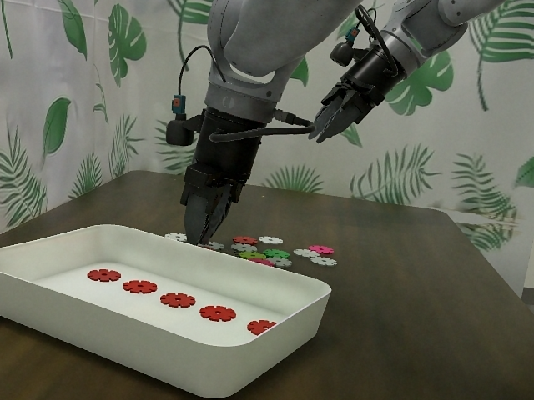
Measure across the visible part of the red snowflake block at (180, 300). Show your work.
Actual size ~ 3.1 cm
Edge pixels: (161, 300), (195, 300)
Apparent size = 195 - 161 = 34 px
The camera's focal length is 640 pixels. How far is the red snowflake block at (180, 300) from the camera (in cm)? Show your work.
Distance from the camera = focal length * actual size / apparent size = 640 * 3.1 / 34 = 58.4 cm
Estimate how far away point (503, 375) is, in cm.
51.9
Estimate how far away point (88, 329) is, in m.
0.463
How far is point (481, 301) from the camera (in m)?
0.699
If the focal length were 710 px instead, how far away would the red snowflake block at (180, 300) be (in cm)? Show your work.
Distance from the camera = focal length * actual size / apparent size = 710 * 3.1 / 34 = 64.7 cm
